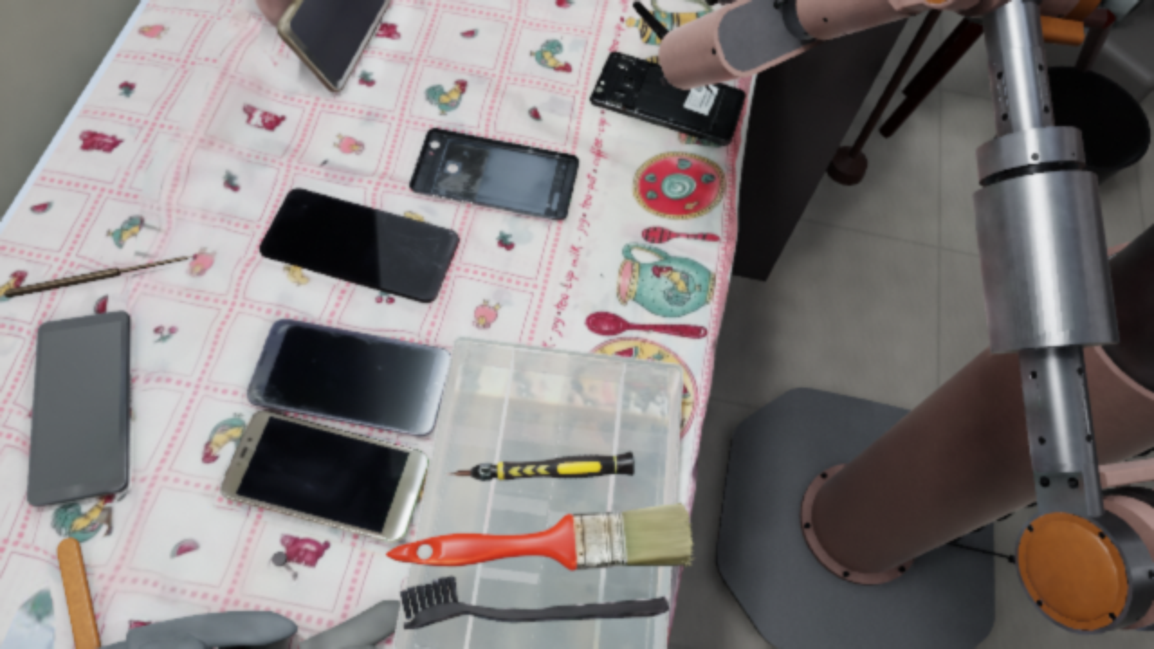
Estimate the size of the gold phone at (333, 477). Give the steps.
Actual size ≈ 15.0 cm
Opposite edges: (234, 450), (418, 500)
Size in the image = √((418 − 234)² + (500 − 450)²) = 191 px
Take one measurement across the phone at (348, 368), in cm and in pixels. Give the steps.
Actual size ≈ 7.9 cm
Opposite edges: (339, 421), (356, 331)
Size in the image = √((356 − 339)² + (421 − 331)²) = 92 px
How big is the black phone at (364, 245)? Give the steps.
Actual size ≈ 16.5 cm
Opposite edges: (274, 220), (448, 269)
Size in the image = √((448 − 274)² + (269 − 220)²) = 181 px
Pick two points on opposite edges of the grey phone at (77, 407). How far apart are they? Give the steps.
Actual size ≈ 7.4 cm
Opposite edges: (32, 407), (129, 409)
Size in the image = √((129 − 32)² + (409 − 407)²) = 97 px
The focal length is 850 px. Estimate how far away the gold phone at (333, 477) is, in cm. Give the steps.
Depth = focal length × actual size ÷ size in the image = 850 × 15.0 ÷ 191 = 66.8 cm
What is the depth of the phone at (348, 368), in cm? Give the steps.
Depth = focal length × actual size ÷ size in the image = 850 × 7.9 ÷ 92 = 73.0 cm
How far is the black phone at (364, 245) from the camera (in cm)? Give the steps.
Depth = focal length × actual size ÷ size in the image = 850 × 16.5 ÷ 181 = 77.5 cm
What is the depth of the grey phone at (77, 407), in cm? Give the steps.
Depth = focal length × actual size ÷ size in the image = 850 × 7.4 ÷ 97 = 64.8 cm
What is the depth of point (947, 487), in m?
1.054
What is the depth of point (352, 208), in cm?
77.0
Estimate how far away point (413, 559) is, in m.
0.581
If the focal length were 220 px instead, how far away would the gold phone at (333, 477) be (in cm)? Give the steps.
Depth = focal length × actual size ÷ size in the image = 220 × 15.0 ÷ 191 = 17.3 cm
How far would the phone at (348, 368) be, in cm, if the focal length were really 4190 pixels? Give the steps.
Depth = focal length × actual size ÷ size in the image = 4190 × 7.9 ÷ 92 = 359.8 cm
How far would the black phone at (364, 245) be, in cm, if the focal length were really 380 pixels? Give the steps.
Depth = focal length × actual size ÷ size in the image = 380 × 16.5 ÷ 181 = 34.6 cm
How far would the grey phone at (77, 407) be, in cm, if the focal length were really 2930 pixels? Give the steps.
Depth = focal length × actual size ÷ size in the image = 2930 × 7.4 ÷ 97 = 223.5 cm
